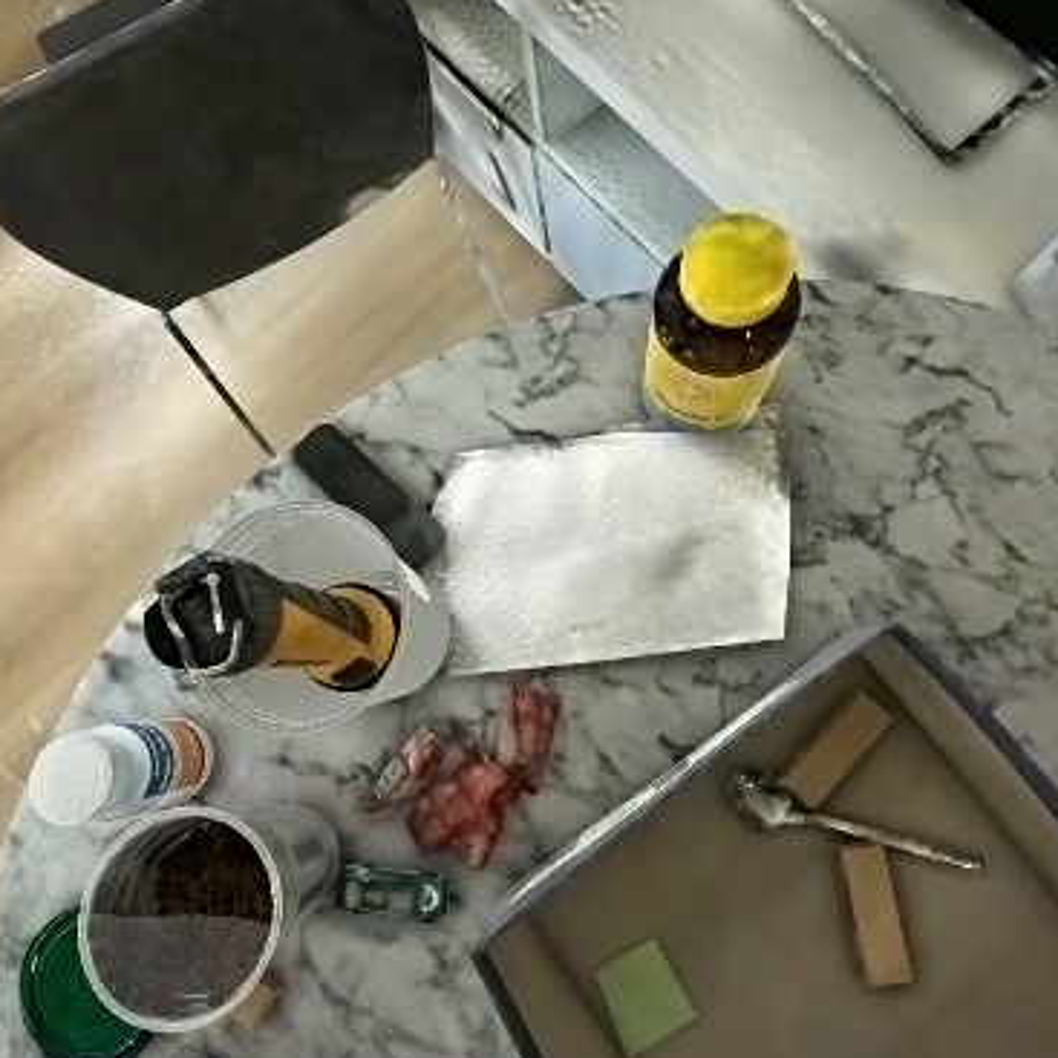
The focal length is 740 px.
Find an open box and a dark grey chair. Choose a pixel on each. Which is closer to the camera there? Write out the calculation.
Open box: pixel (1024, 975), depth ≈ 44.1 cm
Dark grey chair: pixel (258, 110), depth ≈ 65.8 cm
Comparison: 44.1 < 65.8
Answer: open box
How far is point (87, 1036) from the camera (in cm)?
45.8
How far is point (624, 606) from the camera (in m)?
0.48
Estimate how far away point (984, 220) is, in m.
0.69
